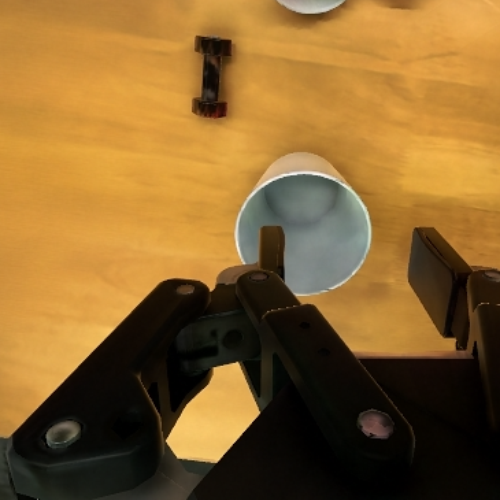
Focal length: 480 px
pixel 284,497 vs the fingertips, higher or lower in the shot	Lower.
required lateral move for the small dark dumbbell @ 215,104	Left.
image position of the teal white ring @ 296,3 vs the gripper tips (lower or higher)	Higher.
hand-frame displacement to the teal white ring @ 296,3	Left: 0.9 centimetres; up: 8.7 centimetres; forward: 14.6 centimetres.
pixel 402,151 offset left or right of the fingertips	Right: 6.8 centimetres.
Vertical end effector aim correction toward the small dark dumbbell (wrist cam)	Up.
